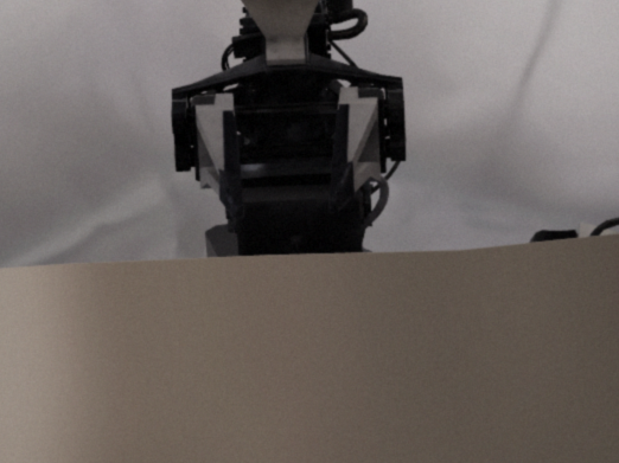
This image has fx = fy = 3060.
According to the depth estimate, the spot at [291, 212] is 7.1 ft from the camera.
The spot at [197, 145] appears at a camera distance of 6.4 ft.
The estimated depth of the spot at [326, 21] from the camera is 6.7 ft.
